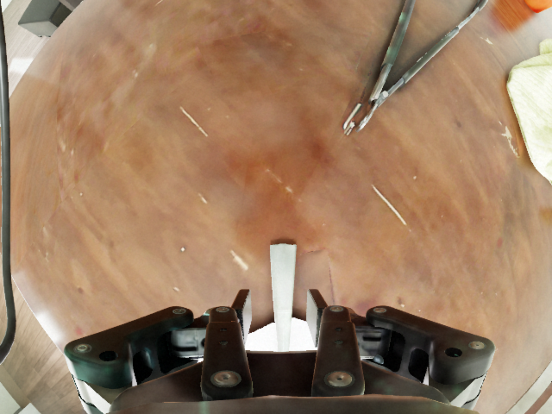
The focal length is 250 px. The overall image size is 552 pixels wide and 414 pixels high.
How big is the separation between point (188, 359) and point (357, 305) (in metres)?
0.158

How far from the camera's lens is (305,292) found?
0.202m

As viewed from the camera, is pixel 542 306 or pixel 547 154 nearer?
pixel 547 154

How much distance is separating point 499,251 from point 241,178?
28.5 cm

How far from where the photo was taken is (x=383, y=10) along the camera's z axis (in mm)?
180

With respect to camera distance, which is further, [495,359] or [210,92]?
[495,359]

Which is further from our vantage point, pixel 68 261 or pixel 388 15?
pixel 68 261

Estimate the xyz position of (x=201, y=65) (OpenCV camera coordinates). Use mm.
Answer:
(-64, -122, 187)

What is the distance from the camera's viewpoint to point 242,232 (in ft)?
0.650

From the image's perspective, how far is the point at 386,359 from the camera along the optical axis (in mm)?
89

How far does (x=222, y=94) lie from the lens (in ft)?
0.621

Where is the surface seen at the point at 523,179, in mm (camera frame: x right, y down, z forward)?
(289, -32, 192)

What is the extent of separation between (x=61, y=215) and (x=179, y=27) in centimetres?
22.6

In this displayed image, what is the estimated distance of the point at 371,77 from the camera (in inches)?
7.35

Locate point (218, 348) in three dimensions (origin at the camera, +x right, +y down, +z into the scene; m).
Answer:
(-0.016, 0.039, 0.061)

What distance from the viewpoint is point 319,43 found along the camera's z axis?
18.5 centimetres

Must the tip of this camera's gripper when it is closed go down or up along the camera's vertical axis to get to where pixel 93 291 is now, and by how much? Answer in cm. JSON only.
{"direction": "down", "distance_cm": 3.0}

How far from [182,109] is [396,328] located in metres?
0.210

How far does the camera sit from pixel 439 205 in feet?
0.640

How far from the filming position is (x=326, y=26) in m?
0.183

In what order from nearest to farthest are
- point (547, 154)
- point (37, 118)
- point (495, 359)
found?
point (547, 154) < point (37, 118) < point (495, 359)

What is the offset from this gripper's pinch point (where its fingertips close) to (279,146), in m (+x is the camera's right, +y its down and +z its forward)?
(0.001, -0.107, 0.046)

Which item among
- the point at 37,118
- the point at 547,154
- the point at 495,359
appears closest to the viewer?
the point at 547,154

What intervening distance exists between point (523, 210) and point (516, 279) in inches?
3.41

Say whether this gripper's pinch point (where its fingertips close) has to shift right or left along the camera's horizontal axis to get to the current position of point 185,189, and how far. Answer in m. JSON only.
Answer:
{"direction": "left", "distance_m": 0.076}

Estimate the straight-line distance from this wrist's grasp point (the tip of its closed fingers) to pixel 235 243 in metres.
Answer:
0.069

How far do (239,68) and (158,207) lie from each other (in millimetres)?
136
